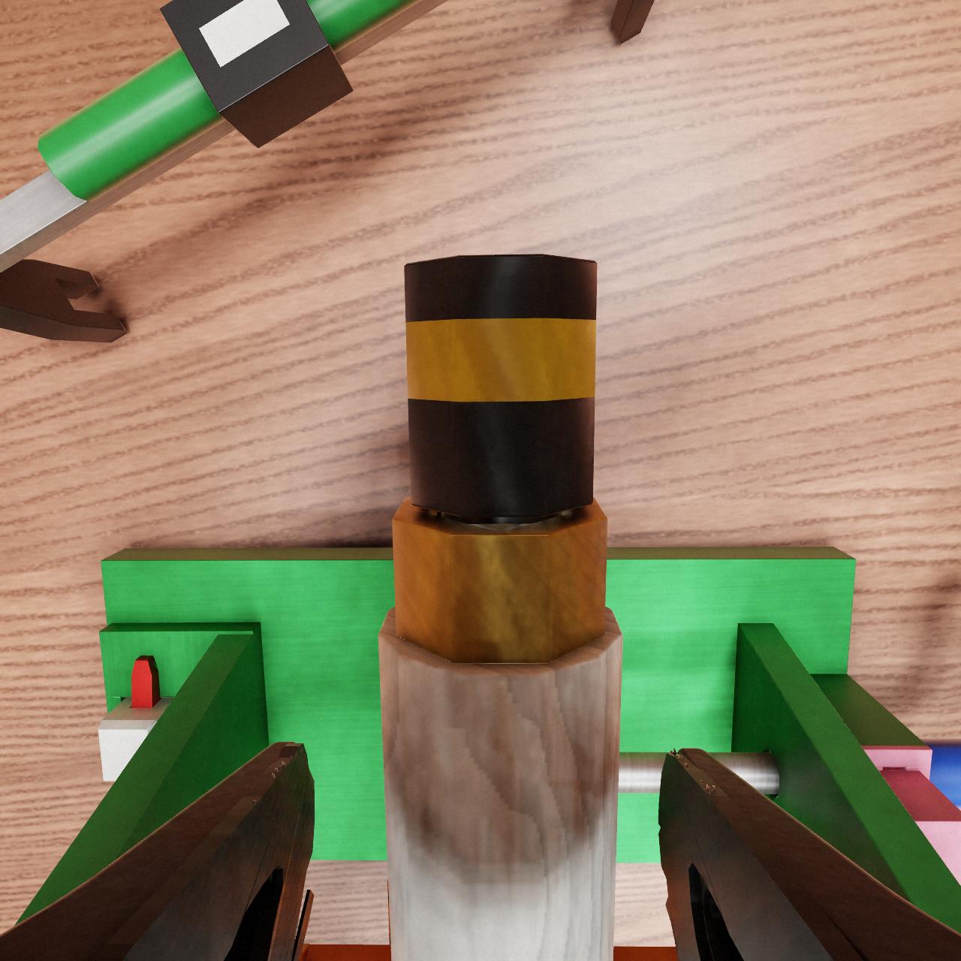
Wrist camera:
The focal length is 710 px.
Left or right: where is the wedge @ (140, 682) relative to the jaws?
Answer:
left
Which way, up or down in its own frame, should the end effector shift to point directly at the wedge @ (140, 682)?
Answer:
down
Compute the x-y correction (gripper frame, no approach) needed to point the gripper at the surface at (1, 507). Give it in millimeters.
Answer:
177 mm to the left, then 32 mm down
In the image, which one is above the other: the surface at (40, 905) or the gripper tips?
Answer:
the gripper tips
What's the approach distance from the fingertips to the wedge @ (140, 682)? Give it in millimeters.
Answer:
125 mm
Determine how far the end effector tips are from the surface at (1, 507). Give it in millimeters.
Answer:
245 mm
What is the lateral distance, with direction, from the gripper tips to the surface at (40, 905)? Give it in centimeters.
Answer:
8.8 cm to the left
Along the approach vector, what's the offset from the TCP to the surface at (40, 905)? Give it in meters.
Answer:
0.032 m
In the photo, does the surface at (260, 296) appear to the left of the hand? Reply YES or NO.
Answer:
YES
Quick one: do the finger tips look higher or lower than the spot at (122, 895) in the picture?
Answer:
higher
